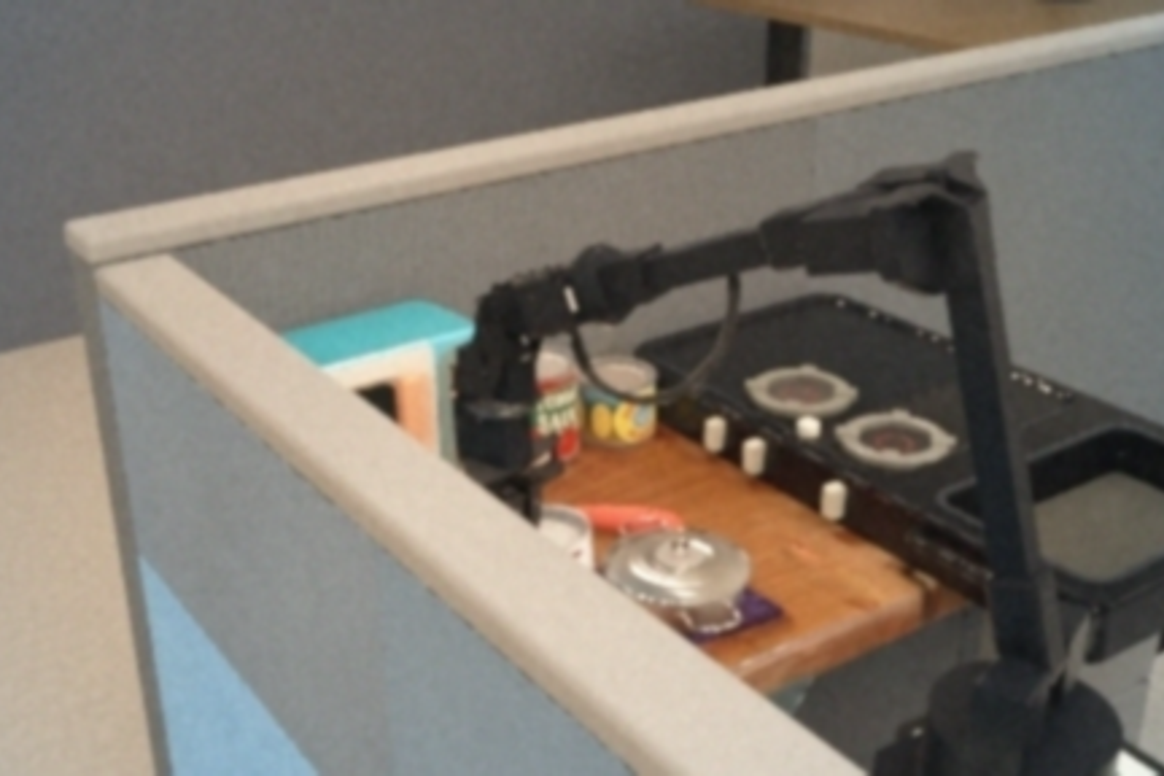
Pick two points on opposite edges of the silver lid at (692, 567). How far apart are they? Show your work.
Real size ≈ 9.3 cm
Edge pixels: (612, 567), (748, 567)
Size in pixels = 748 − 612 = 136 px
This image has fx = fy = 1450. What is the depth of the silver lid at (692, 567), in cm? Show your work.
Depth = focal length × real size ÷ size in pixels = 1450 × 9.3 ÷ 136 = 99.2 cm
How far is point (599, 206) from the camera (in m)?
1.302
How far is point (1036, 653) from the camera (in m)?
0.757
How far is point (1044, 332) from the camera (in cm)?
174.4
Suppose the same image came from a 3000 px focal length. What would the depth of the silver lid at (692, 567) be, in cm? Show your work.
Depth = focal length × real size ÷ size in pixels = 3000 × 9.3 ÷ 136 = 205.1 cm
